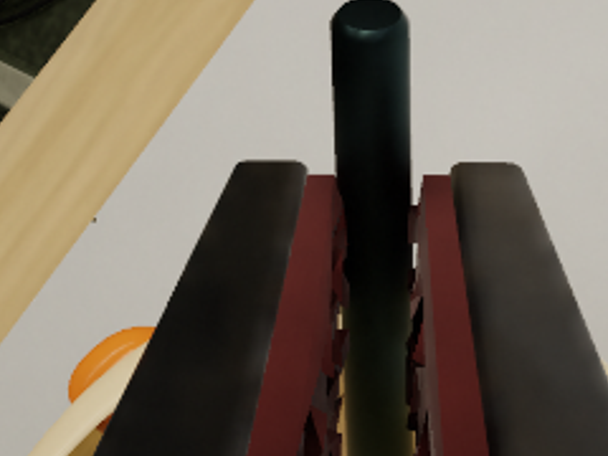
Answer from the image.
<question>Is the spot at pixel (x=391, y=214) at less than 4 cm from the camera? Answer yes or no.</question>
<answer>no</answer>
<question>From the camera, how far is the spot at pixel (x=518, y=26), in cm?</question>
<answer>approximately 25.1 cm</answer>
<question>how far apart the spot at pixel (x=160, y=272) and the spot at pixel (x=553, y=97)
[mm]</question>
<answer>approximately 115 mm</answer>
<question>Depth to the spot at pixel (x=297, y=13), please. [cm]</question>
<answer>approximately 29.4 cm</answer>
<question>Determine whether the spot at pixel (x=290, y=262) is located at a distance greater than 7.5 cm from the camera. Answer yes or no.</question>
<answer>no</answer>
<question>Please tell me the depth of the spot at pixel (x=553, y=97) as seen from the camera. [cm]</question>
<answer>approximately 23.5 cm</answer>
